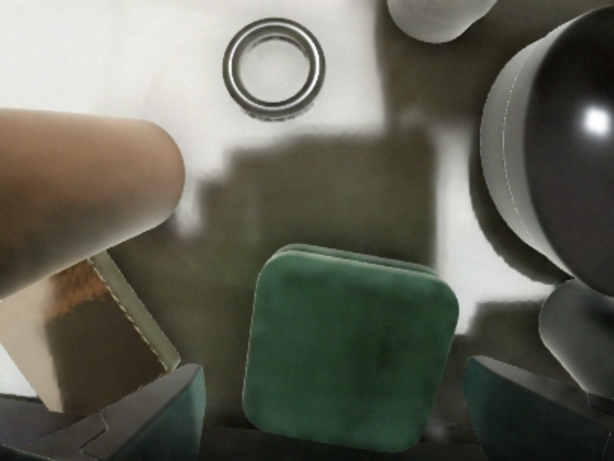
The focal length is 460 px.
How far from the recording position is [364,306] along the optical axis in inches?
4.41

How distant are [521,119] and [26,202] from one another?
93 mm

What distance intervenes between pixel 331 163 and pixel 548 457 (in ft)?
0.299

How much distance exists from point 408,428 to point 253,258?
66mm

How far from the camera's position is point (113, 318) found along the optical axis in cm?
13.1

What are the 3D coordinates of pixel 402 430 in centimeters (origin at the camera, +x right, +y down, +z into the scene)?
(2.7, 5.4, 11.8)

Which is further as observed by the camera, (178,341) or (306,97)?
(178,341)

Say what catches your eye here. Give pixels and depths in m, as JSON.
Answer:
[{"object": "metal ring", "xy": [294, 33], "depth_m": 0.116}, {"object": "green compact", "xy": [346, 350], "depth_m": 0.114}, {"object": "tall beige bottle", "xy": [21, 213], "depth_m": 0.057}]

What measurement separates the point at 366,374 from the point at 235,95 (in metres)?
0.081

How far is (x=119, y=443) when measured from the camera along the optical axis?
0.189 ft

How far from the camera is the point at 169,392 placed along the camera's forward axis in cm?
8.1

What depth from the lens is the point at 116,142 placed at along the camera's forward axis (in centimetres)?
9.2

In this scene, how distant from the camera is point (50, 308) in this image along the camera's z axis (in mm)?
132

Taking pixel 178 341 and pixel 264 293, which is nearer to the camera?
pixel 264 293

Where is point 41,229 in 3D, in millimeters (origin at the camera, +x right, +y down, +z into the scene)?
(-40, -1, 63)

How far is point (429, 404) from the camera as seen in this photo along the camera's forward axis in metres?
0.116

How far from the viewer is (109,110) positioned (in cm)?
13.0
